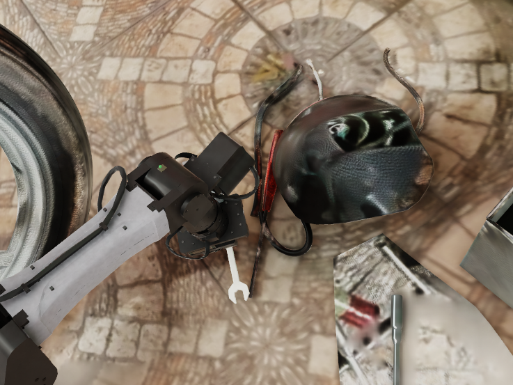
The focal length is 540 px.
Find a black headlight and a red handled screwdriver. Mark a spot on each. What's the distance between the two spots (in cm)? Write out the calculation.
Black headlight: pixel (328, 147), depth: about 84.7 cm
Red handled screwdriver: pixel (271, 183), depth: about 98.2 cm
Gap in the image plane: about 10.8 cm
Depth gap = 98.2 - 84.7 = 13.5 cm
Straight-line distance = sqrt(gap in the image plane^2 + depth gap^2) = sqrt(10.8^2 + 13.5^2) = 17.3 cm
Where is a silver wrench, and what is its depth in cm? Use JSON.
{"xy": [236, 285], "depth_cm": 83.6}
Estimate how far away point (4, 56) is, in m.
0.66
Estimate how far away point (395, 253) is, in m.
0.91
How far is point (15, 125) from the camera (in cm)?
73.4
